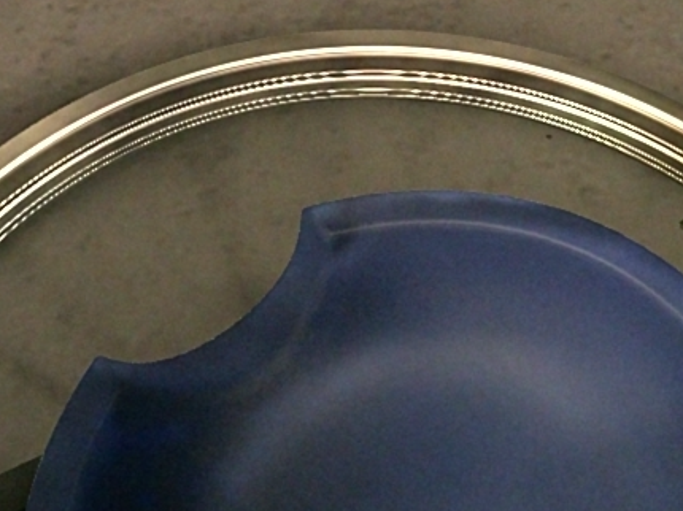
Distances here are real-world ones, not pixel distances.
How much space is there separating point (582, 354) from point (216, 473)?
33 mm

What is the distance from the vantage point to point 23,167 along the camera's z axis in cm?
12.3

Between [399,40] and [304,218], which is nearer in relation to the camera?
[304,218]

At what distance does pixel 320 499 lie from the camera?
6.9 centimetres

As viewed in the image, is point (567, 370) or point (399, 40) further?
point (399, 40)

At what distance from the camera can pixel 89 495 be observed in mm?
61

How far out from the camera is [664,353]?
68mm

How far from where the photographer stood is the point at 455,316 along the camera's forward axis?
73 millimetres

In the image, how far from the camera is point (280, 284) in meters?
0.07

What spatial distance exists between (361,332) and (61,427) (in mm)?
27

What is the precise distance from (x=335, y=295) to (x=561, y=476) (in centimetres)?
2.5

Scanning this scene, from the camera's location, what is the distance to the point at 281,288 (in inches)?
2.86

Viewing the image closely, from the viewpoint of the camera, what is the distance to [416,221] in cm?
7.0

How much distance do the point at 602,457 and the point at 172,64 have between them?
0.300 ft

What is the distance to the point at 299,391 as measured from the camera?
0.235 ft

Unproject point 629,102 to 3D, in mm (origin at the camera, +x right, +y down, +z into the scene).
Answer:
(45, -24, 129)

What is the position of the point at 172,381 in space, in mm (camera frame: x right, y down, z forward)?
(-14, 11, 68)

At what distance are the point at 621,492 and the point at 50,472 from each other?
4.7 centimetres

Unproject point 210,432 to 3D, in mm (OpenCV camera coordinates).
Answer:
(-11, 15, 69)
